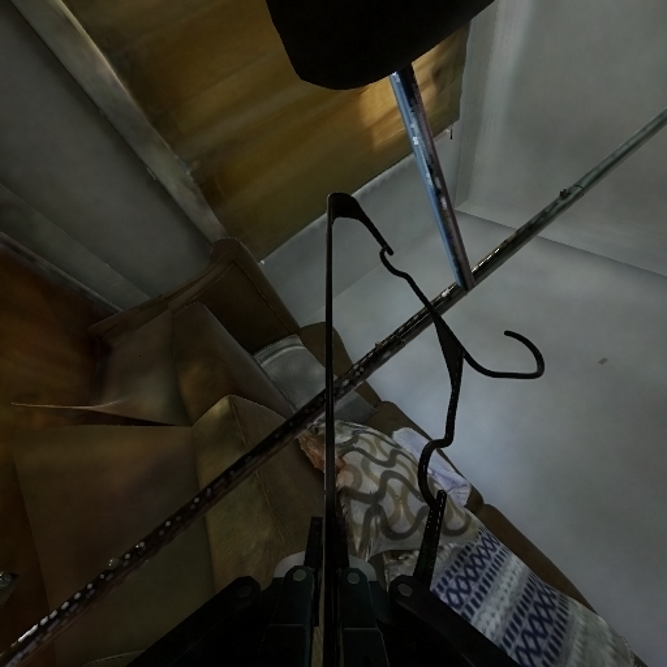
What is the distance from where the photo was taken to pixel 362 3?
0.079 metres

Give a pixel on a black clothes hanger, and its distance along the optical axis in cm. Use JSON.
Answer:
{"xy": [343, 207], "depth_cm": 29.8}

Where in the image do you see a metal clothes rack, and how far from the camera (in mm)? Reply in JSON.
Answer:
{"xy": [459, 267], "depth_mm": 291}

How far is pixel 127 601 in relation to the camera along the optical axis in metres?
0.415

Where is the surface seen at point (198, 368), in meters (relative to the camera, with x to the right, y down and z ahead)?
(-0.380, 0.097, 0.679)

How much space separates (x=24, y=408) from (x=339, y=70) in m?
1.005

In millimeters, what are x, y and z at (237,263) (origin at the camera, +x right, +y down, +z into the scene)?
(-405, -295, 1017)

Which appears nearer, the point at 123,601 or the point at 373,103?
the point at 123,601

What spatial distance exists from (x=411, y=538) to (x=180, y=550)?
51.7cm

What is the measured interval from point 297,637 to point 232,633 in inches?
1.20

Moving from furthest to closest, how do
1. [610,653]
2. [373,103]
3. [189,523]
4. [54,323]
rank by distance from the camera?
[373,103]
[54,323]
[610,653]
[189,523]

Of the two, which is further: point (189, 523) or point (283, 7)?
point (189, 523)

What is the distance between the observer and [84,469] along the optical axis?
531 millimetres

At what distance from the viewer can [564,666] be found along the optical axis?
1.708ft

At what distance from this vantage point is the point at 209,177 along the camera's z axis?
1.029 m

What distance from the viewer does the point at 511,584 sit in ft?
2.081

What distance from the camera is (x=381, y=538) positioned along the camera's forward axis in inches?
22.55

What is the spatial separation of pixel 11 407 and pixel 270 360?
2.564 feet

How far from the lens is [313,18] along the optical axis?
10.5 centimetres
